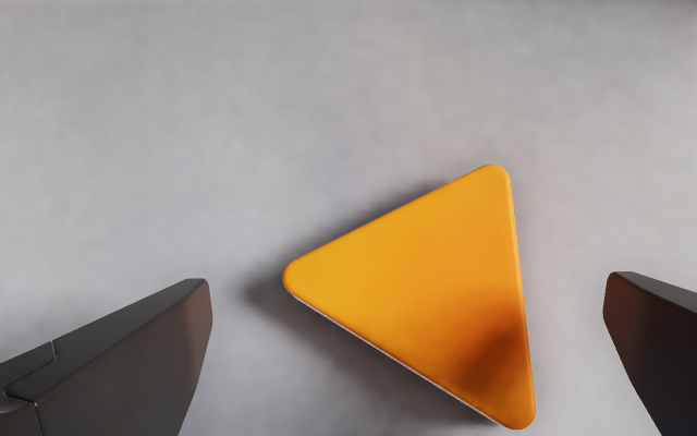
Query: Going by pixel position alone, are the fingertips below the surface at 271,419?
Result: No
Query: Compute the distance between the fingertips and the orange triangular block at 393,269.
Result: 16 mm
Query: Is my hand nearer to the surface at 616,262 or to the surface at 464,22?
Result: The surface at 616,262
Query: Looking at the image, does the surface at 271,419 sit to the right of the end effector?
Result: No
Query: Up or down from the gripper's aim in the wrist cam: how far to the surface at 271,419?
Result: Down by 36 mm
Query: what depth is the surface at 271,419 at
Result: 133 mm
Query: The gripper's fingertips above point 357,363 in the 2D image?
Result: Yes
